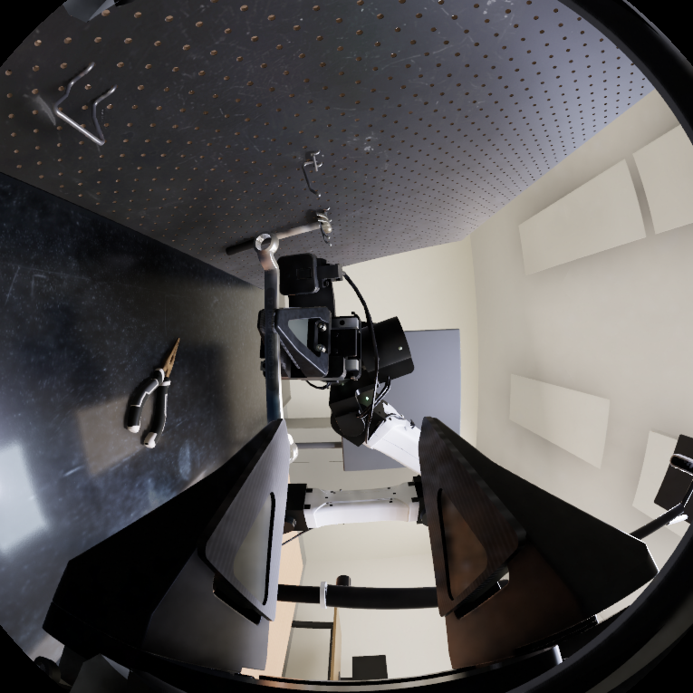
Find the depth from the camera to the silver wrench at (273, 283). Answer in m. 0.228
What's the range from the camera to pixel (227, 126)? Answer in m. 0.185
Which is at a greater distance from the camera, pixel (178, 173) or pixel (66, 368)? pixel (178, 173)
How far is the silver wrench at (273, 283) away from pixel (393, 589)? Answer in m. 0.386
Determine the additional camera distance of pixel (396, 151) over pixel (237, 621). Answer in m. 0.247
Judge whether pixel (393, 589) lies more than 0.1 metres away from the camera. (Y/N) Y
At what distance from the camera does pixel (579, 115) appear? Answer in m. 0.209
